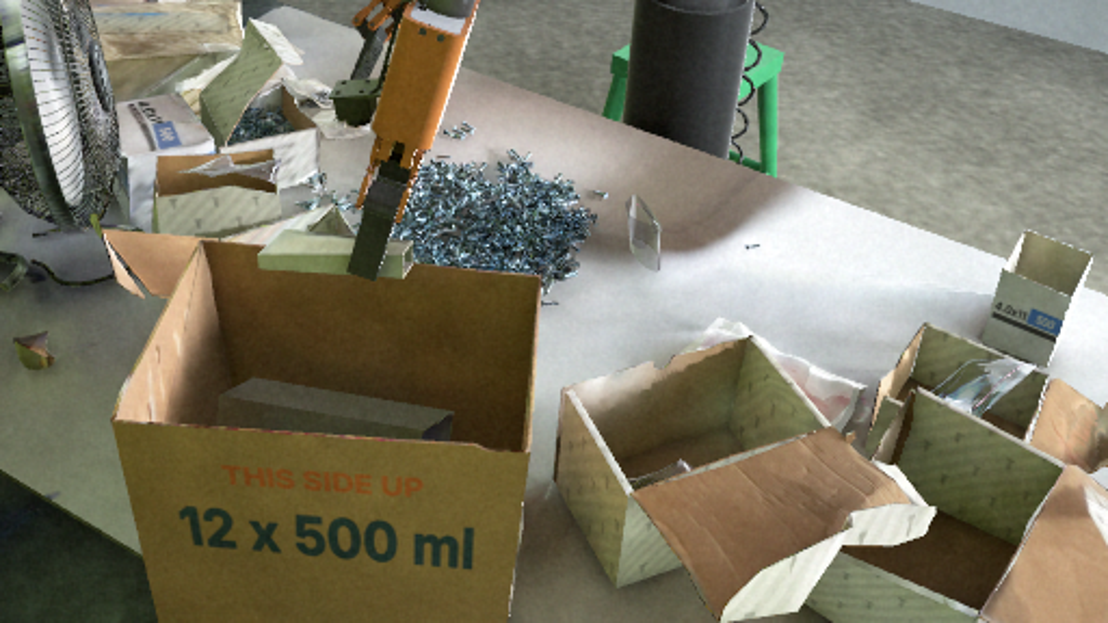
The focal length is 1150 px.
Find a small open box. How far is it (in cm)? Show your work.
Pixel: (1031, 316)
Endpoints: (1013, 354), (1056, 240)
Span in pixels = sqrt((1056 - 1013)**2 + (354 - 240)**2) = 122 px
Actual span ~ 13.3 cm
Distance from the camera = focal length * actual span / span in pixels = 1150 * 13.3 / 122 = 125.4 cm
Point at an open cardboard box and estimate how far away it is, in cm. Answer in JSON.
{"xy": [148, 262], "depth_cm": 105.2}
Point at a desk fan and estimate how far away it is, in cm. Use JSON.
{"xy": [48, 109], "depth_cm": 109.4}
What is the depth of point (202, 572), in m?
0.85
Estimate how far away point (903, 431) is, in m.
1.03
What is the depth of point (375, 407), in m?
0.93
